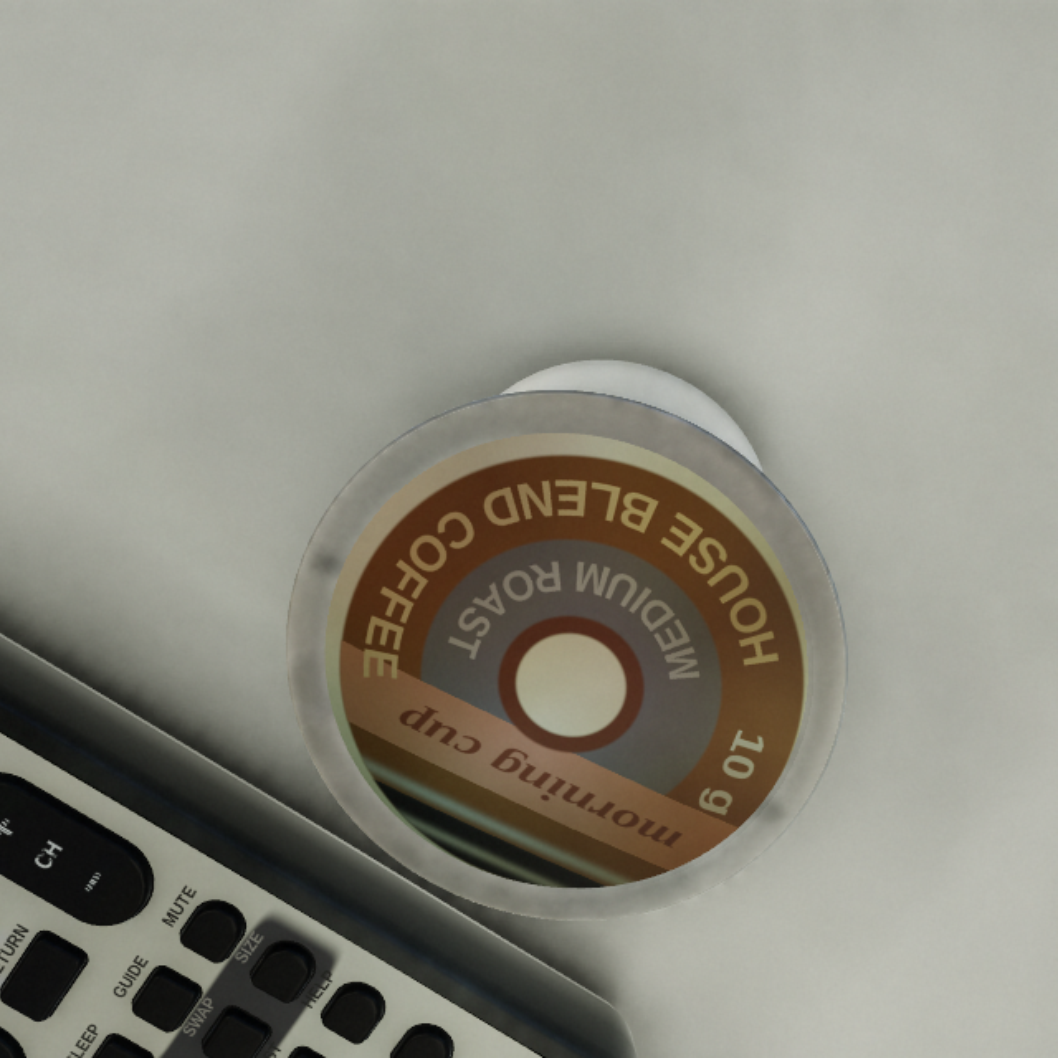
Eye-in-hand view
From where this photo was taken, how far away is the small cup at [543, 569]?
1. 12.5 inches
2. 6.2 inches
2
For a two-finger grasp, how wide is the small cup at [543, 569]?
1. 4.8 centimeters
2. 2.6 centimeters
1
